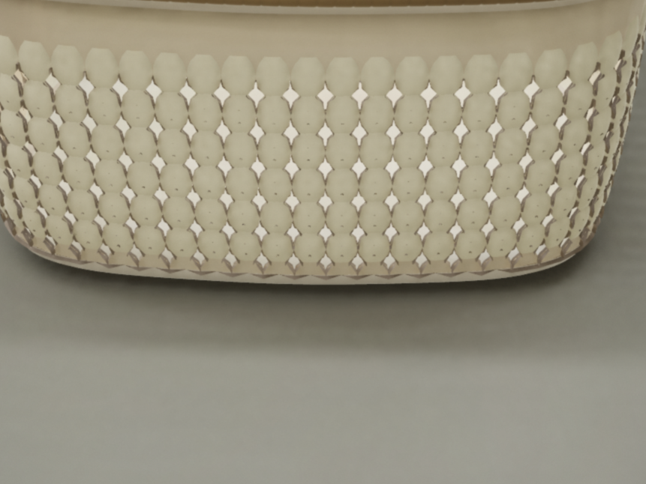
the spot at pixel (x=4, y=291) camera distance - 85.0 cm.
the beige basket at pixel (x=536, y=96) camera distance - 78.0 cm.
the spot at pixel (x=104, y=452) camera distance - 76.7 cm.
the spot at pixel (x=85, y=385) camera distance - 80.0 cm.
